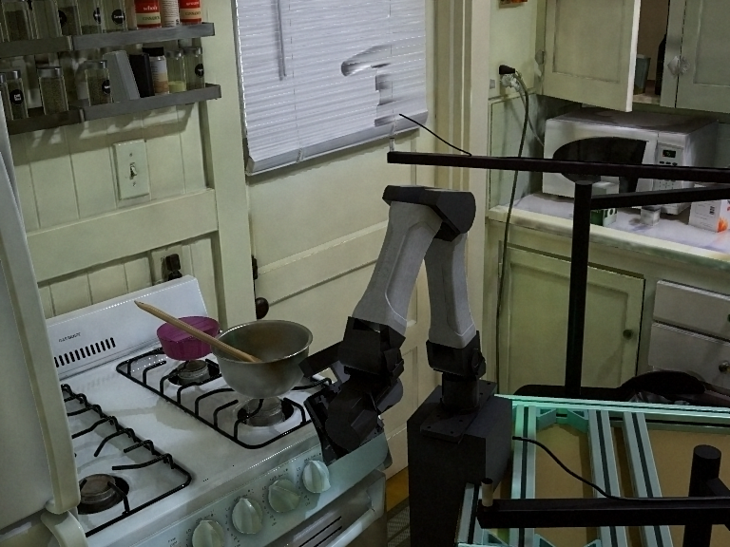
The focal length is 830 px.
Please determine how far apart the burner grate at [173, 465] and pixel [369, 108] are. ~1.29 m
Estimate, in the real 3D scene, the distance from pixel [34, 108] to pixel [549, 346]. ~1.75 m
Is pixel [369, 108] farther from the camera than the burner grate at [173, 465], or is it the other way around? pixel [369, 108]
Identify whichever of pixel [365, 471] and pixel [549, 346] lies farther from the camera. pixel [549, 346]
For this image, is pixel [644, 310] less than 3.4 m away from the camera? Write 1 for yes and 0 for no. 1
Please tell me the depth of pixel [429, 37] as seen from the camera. ~2.46 m
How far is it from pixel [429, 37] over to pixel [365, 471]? ~1.47 m
